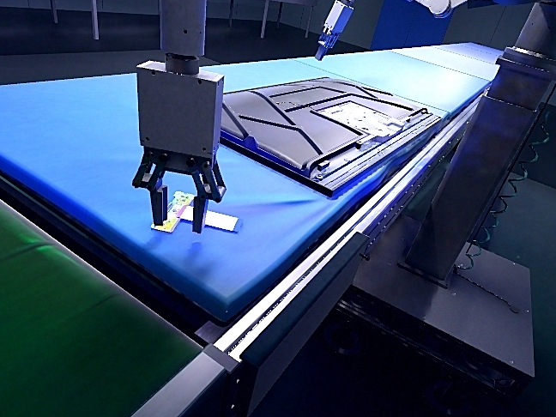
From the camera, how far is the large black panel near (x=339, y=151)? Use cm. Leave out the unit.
87.9
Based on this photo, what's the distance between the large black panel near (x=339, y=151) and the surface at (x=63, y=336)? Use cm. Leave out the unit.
65.5
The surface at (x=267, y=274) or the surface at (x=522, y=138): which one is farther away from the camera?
surface at (x=522, y=138)
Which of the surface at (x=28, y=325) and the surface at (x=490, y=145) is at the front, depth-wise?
surface at (x=28, y=325)
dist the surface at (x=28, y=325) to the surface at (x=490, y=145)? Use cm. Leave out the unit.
105.1
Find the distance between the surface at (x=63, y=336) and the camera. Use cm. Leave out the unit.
41.8
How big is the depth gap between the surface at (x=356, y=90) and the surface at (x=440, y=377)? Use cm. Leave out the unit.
23.4
